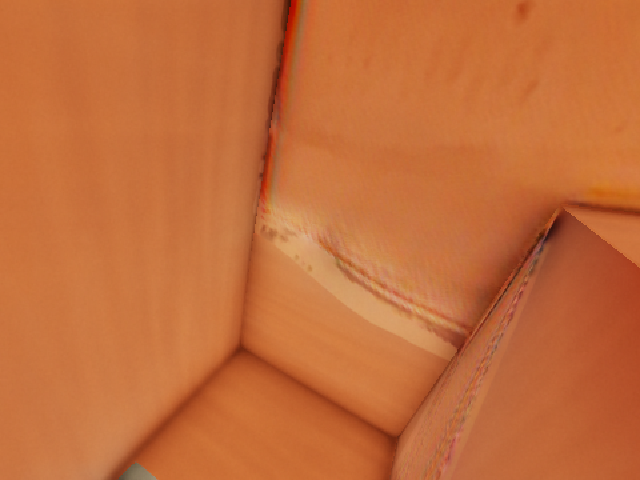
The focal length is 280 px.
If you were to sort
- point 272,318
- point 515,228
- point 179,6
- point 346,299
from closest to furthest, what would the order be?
point 179,6 < point 515,228 < point 346,299 < point 272,318

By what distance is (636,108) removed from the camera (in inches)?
2.38

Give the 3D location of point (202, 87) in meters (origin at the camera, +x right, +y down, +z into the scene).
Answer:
(-0.029, -0.037, 0.064)

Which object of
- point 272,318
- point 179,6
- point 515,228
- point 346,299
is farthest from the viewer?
point 272,318

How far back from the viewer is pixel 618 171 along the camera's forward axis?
6.5 centimetres

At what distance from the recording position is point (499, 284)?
0.267 feet

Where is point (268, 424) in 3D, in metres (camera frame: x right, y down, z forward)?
(-0.022, 0.076, 0.113)

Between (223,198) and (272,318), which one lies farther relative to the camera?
(272,318)

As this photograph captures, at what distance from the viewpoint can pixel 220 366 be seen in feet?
0.43

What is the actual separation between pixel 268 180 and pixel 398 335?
2.89 inches

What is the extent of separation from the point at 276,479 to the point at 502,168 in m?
0.12

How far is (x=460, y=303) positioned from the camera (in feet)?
0.29

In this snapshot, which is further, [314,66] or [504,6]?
[314,66]

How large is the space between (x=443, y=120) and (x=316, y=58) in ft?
0.14

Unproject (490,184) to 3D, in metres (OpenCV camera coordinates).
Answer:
(0.044, -0.015, 0.075)

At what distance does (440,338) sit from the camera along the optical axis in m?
0.09

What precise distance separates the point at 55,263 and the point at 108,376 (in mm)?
41

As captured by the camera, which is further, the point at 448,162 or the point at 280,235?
the point at 280,235

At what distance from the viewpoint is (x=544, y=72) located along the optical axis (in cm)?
6.4

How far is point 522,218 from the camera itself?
74mm

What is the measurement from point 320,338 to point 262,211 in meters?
0.06

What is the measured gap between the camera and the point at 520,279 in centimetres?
7.3

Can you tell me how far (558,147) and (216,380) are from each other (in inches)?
5.75
